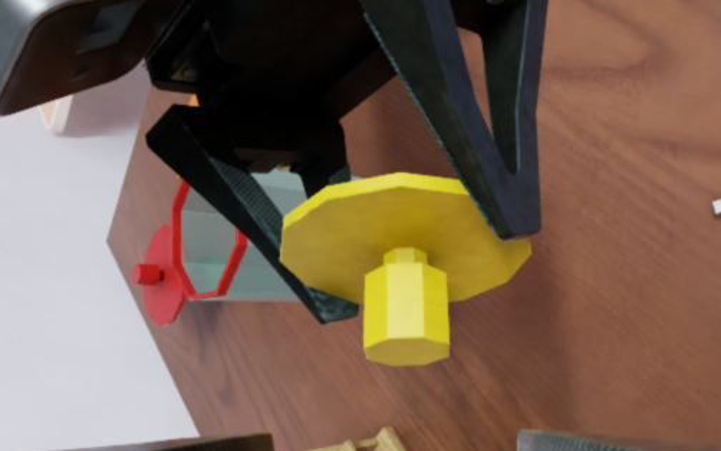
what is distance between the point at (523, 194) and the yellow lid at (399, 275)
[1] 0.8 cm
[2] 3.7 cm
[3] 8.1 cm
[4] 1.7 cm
[2]

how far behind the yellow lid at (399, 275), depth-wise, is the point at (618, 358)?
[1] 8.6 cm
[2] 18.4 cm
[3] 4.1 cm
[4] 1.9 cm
[2]

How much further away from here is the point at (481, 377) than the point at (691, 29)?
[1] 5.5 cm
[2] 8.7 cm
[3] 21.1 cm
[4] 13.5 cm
[2]

